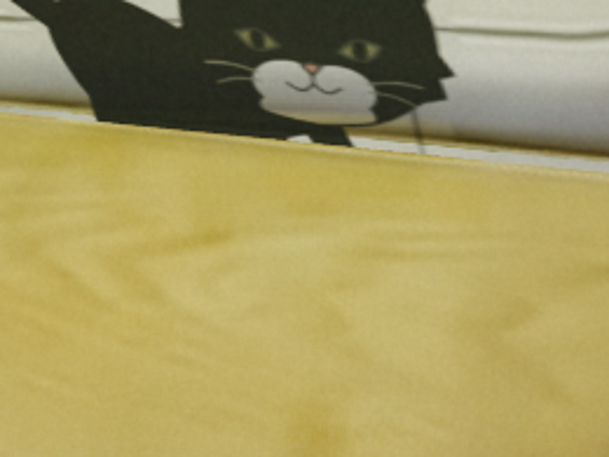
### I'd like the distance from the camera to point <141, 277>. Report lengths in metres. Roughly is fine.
0.36 m.

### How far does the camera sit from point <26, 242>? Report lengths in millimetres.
383 mm.

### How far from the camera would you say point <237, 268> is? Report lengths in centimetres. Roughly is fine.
35 cm.

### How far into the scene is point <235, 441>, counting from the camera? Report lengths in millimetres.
311 mm.

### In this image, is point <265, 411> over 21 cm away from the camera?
Yes.

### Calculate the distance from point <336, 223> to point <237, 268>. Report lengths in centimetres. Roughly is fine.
4 cm.

